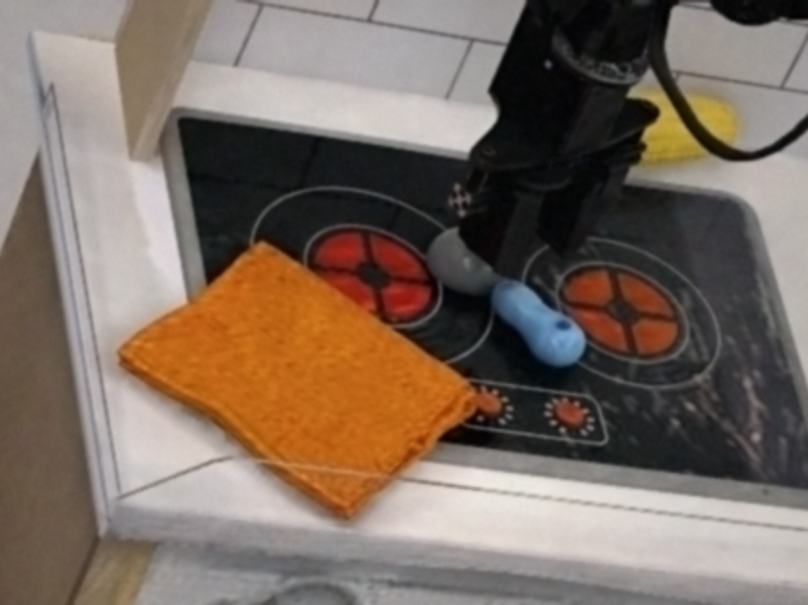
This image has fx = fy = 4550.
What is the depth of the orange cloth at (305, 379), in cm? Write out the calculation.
Real size ~ 11.2 cm
Opposite edges: (190, 301), (420, 457)
Size in pixels = sqrt((420 - 190)**2 + (457 - 301)**2) = 278 px
Distance from the camera = focal length * real size / size in pixels = 4550 * 11.2 / 278 = 183.3 cm
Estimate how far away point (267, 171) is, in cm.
191.7
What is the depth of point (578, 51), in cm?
178.2
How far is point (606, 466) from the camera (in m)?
1.851
